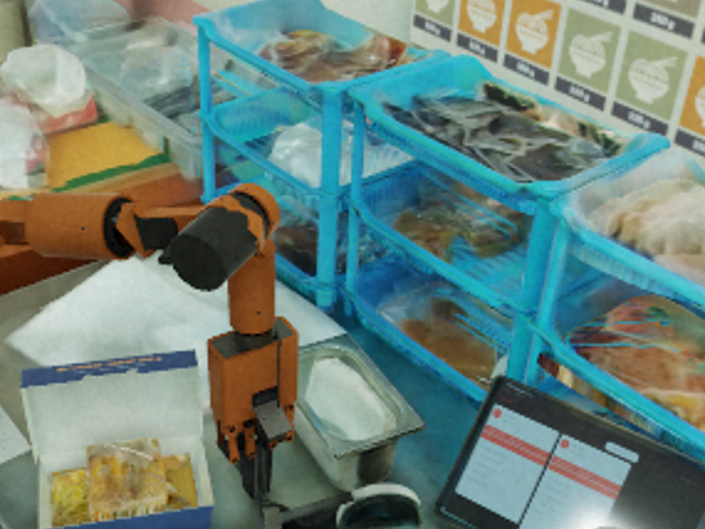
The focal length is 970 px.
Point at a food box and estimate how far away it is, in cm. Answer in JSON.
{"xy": [162, 394], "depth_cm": 100.6}
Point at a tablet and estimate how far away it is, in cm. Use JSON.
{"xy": [518, 485], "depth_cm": 97.4}
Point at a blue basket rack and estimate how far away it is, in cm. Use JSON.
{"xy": [221, 28], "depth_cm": 130.2}
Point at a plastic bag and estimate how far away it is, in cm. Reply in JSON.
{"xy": [8, 142], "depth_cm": 154.2}
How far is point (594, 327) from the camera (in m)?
1.01
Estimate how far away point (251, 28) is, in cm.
132.9
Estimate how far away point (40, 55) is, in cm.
172.5
